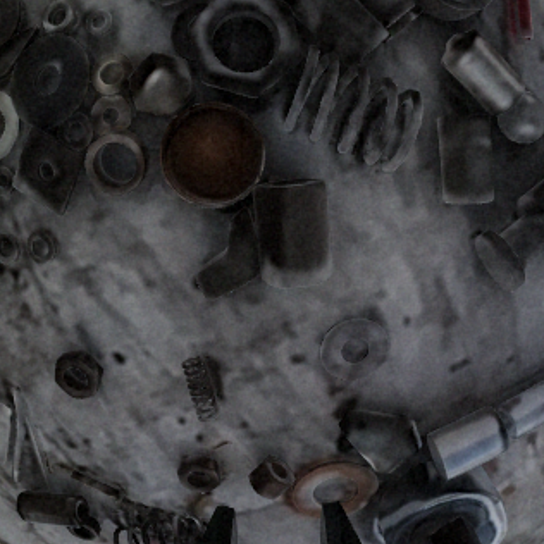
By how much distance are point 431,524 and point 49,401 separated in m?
0.133

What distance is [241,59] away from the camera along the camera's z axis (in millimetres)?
94

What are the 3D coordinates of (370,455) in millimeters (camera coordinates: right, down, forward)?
(33, 62, 130)

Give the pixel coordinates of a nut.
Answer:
[271,484]

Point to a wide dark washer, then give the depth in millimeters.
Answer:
(64, 109), 92 millimeters

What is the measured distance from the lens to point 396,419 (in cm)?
12.5

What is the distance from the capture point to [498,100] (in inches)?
3.41

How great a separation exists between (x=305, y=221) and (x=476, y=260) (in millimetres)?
57

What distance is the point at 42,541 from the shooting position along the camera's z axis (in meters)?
0.150

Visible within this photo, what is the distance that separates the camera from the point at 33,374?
12.0 centimetres

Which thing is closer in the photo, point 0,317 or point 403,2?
point 403,2

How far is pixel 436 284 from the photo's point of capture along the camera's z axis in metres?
0.114

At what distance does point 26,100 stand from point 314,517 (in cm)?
16.9

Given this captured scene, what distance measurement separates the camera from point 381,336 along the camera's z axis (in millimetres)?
116

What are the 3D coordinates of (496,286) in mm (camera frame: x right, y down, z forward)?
(68, 5, 115)

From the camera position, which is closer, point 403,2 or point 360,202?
point 403,2

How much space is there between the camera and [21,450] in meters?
0.126

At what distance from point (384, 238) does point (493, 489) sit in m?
0.098

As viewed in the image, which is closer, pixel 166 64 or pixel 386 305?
pixel 166 64
